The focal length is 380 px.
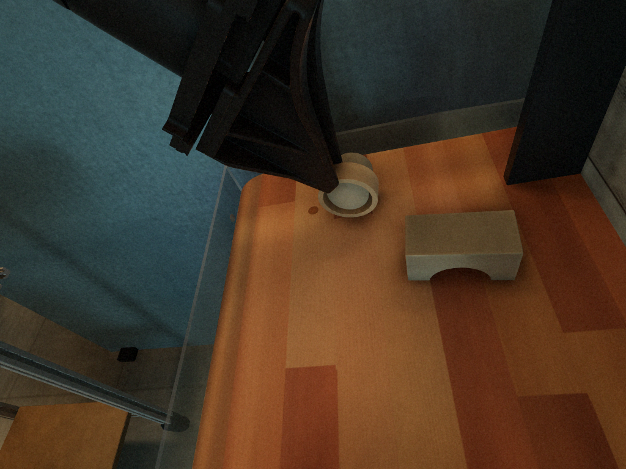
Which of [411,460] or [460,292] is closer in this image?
[411,460]

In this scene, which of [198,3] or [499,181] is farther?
[499,181]

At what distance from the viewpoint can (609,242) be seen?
0.21 m

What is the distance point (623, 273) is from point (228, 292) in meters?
0.23

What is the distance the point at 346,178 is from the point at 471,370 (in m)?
0.13

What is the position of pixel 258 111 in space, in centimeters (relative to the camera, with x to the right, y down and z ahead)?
(-2.9, -6.4, 19.6)

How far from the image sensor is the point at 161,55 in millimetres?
168

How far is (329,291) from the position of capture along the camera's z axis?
0.24 meters

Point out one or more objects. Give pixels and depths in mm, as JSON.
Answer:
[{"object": "arch block", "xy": [488, 230], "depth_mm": 206}, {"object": "hollow ring", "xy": [355, 172], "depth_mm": 238}]

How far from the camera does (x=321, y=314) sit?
23.4cm

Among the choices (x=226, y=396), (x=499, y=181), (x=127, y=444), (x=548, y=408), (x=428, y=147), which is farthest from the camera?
(x=127, y=444)

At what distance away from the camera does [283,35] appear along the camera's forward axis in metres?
0.16

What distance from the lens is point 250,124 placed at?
7.92 inches

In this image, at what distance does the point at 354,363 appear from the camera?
211mm

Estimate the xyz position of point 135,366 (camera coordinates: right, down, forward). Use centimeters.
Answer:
(-41.4, 30.7, 87.7)

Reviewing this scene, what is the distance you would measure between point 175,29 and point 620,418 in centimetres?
25.6

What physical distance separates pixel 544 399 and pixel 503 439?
0.03m

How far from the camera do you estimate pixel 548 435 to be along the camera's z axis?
17.0 centimetres
